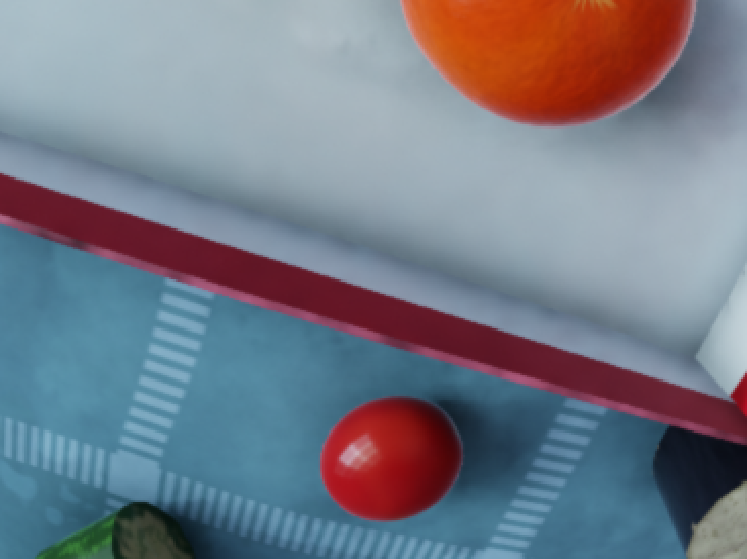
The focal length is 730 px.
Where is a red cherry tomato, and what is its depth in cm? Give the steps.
Pixel: (366, 464)
Endpoints: (326, 491), (455, 426)
Apparent span = √((455 − 326)² + (491 − 426)²) = 144 px
Actual span ≈ 2.8 cm
Depth = focal length × actual span / apparent span = 730 × 2.8 / 144 = 14.2 cm
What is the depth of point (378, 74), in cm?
12.3
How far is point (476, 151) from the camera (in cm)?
12.7
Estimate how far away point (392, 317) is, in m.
0.114
